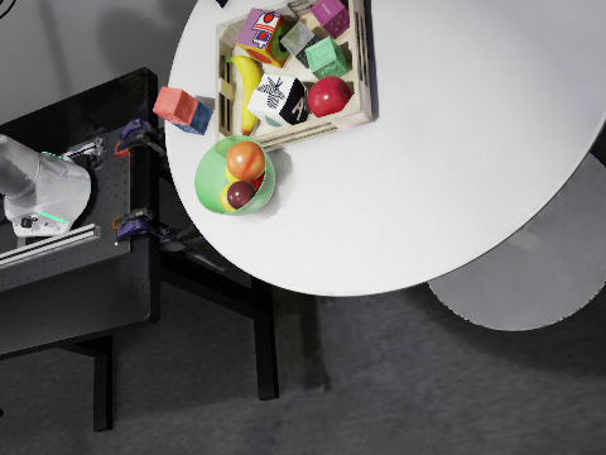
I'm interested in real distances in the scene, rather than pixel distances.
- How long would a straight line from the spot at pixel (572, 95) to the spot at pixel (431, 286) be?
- about 1.21 m
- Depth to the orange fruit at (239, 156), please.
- about 1.42 m
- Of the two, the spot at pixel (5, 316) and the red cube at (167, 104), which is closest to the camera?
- the red cube at (167, 104)
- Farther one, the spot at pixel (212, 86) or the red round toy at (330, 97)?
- the spot at pixel (212, 86)
